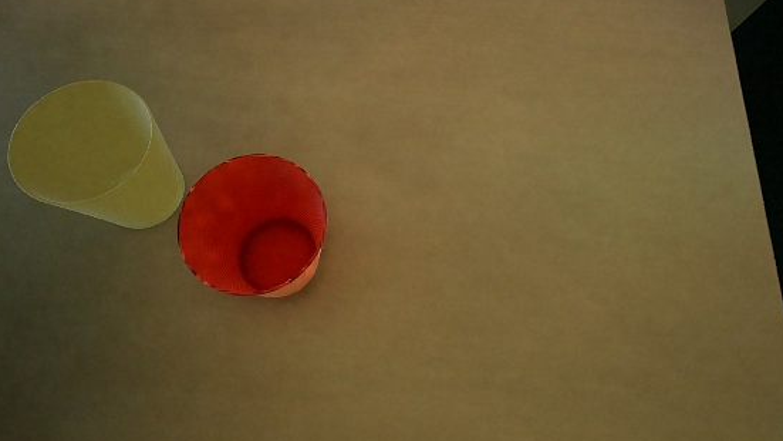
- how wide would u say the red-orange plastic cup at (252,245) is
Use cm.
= 7.6
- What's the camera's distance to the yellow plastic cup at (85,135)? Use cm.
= 29.6
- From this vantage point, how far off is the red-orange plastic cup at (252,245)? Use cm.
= 31.7
